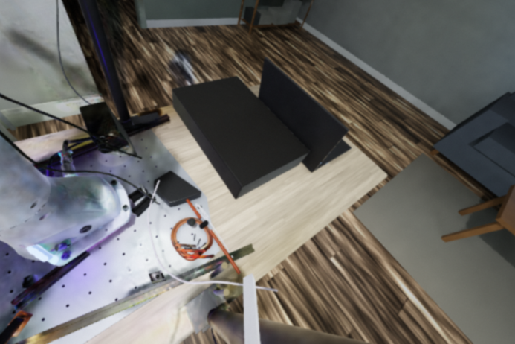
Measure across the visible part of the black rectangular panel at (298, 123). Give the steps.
Real size ≈ 41.5 cm
Edges: (259, 88), (337, 157)
Size in the image = √((337 − 259)² + (157 − 88)²) = 104 px
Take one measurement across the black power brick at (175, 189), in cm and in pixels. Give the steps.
Real size ≈ 8.2 cm
Edges: (166, 204), (183, 179)
Size in the image = √((183 − 166)² + (204 − 179)²) = 30 px
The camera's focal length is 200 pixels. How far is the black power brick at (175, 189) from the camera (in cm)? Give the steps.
Distance = focal length × real size / size in the image = 200 × 8.2 / 30 = 54.7 cm
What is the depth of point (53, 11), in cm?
109.8
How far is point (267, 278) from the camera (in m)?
1.177
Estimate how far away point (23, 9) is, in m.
1.035
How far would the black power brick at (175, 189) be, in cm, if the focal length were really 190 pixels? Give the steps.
Distance = focal length × real size / size in the image = 190 × 8.2 / 30 = 51.9 cm
